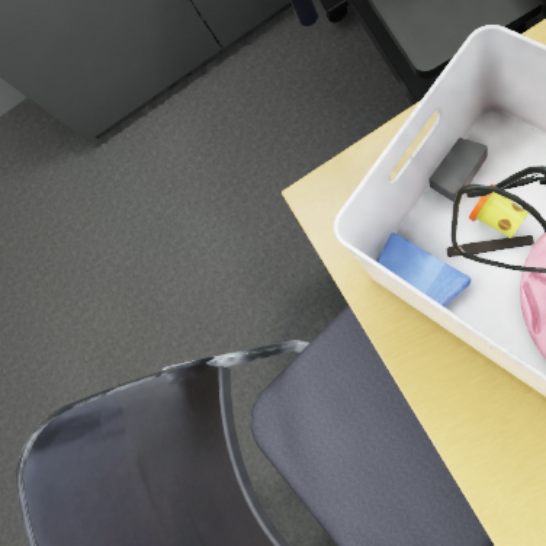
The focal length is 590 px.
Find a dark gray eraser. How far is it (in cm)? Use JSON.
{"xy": [459, 173], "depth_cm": 72.6}
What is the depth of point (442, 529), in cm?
88.4
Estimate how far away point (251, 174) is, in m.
2.01
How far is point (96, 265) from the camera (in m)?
2.06
